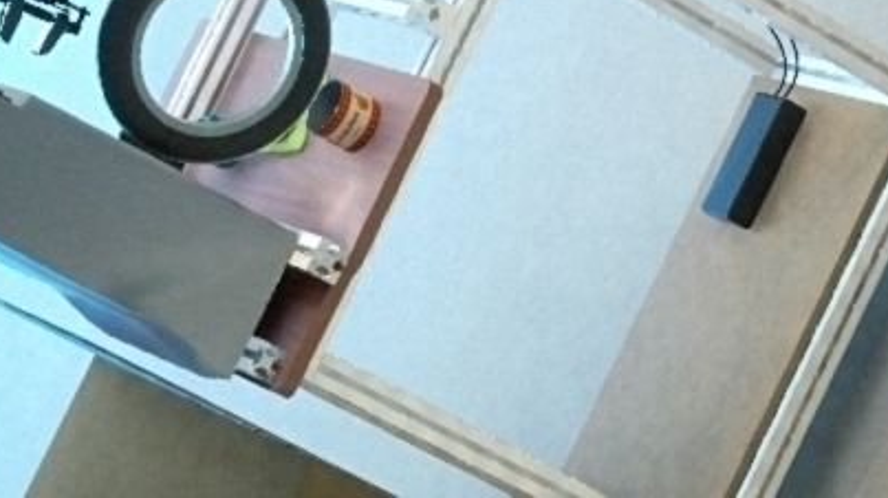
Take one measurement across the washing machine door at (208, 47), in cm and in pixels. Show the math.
Actual span ≈ 25.4 cm
Opposite edges: (96, 76), (330, 17)
Apparent span = sqrt((330 - 96)^2 + (76 - 17)^2) = 241 px
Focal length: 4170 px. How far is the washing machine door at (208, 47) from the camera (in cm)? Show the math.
Distance = focal length * actual span / apparent span = 4170 * 25.4 / 241 = 439.5 cm
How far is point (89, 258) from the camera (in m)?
4.291
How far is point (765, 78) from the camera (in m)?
5.033
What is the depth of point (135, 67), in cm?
431.3
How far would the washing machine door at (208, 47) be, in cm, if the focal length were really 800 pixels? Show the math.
Distance = focal length * actual span / apparent span = 800 * 25.4 / 241 = 84.3 cm
